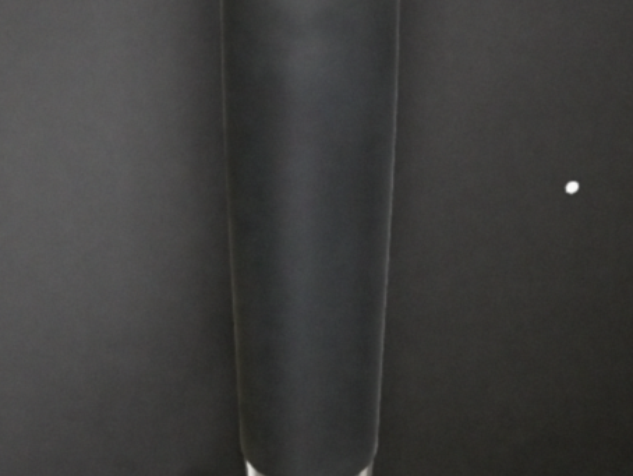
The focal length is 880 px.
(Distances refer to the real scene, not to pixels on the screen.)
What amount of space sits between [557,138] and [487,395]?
0.097ft

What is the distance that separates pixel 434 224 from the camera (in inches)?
3.38

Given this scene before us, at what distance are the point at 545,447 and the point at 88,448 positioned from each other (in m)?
0.051

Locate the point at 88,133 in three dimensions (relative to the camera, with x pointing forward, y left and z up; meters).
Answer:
(0.078, 0.021, 0.009)

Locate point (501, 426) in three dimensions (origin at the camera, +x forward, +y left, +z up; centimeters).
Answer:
(9.8, -2.0, -2.1)

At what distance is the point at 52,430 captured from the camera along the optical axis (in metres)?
0.093

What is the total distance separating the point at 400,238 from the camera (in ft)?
0.283

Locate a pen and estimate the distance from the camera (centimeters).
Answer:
[308,228], 5.3 centimeters

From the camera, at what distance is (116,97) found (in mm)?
77

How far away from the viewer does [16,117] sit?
77 mm

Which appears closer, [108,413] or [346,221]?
[346,221]

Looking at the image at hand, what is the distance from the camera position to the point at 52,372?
0.293 feet

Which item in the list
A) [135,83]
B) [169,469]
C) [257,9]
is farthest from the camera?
[169,469]

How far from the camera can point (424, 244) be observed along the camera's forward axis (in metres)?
0.087

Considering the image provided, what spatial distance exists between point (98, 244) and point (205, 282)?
11mm

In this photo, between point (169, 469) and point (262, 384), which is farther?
point (169, 469)

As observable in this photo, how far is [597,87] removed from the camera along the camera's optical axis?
0.081 meters
